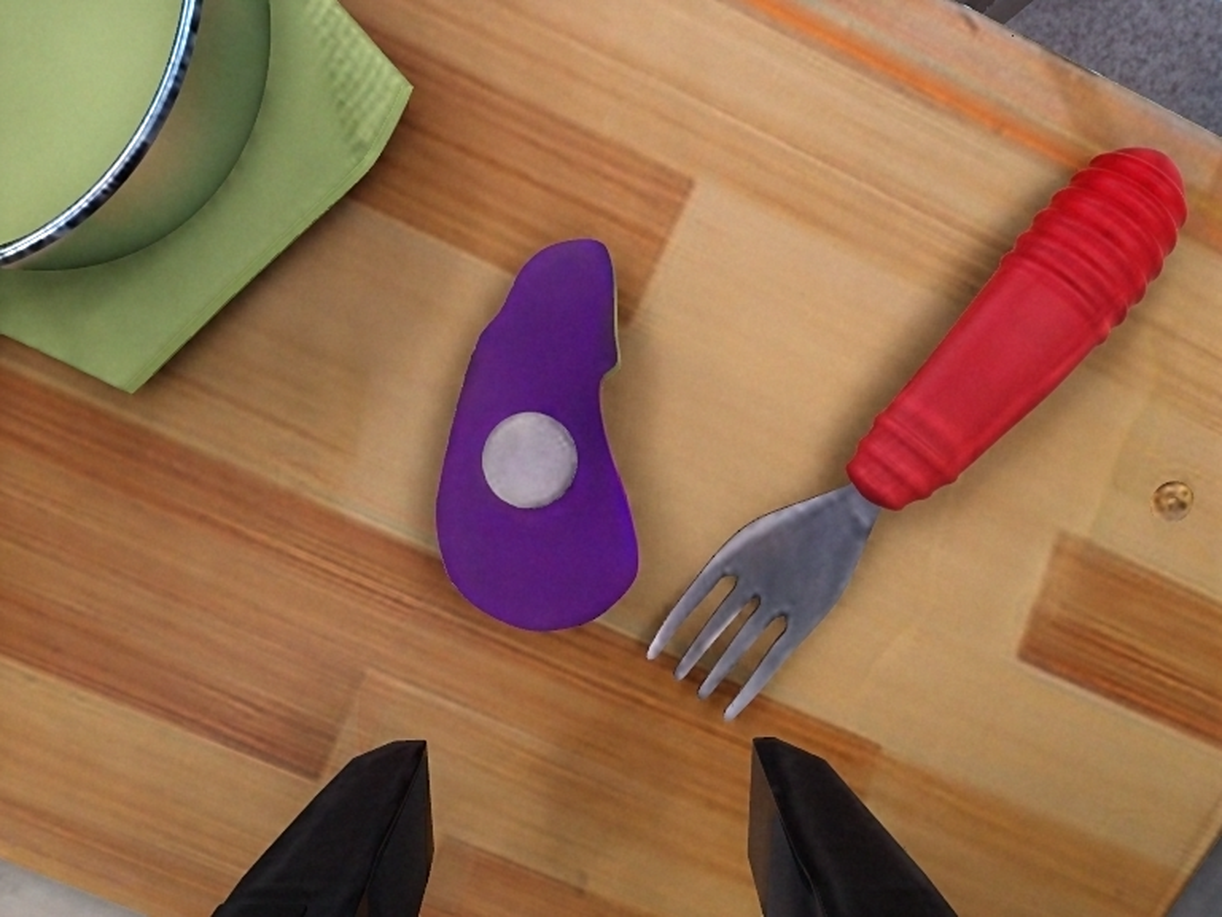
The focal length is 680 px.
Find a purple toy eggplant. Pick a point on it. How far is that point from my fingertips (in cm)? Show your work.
Where the fingertips would meet: at (591, 789), depth ≈ 11.7 cm
Purple toy eggplant: at (513, 507), depth ≈ 12.0 cm
Ahead = object depth - fingertip depth = 12.0 - 11.7 = 0.3 cm
Right of the fingertips ≈ -1.4 cm
Down from the fingertips ≈ -4.9 cm
Straight-line distance = √(ahead² + right² + down²) = √(0.3² + (-1.4)² + (-4.9)²) = 5.1 cm
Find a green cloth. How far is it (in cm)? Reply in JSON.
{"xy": [341, 96], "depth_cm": 11.6}
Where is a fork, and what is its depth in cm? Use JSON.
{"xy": [1106, 253], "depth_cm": 11.5}
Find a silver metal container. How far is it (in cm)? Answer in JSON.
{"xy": [188, 159], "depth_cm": 10.5}
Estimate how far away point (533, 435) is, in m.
0.119
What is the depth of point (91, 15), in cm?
11.3
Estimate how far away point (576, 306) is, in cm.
12.0
